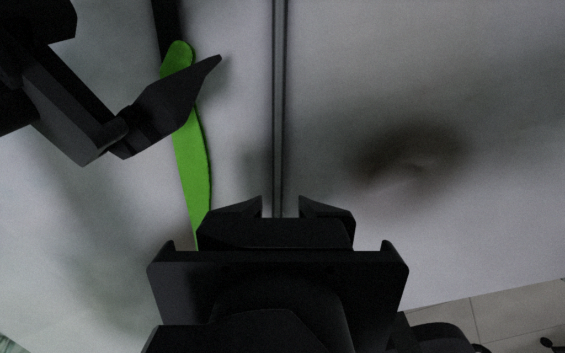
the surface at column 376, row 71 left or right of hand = right
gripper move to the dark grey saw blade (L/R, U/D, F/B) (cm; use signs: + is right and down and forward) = -0.1, -14.3, 2.3
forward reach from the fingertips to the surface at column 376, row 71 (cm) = 3.4
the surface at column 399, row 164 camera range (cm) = 21.2
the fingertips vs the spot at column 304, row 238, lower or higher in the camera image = higher
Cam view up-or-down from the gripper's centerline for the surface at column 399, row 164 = up
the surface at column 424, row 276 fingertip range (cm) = 23.0
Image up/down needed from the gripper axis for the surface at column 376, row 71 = up
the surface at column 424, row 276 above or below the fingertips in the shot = below
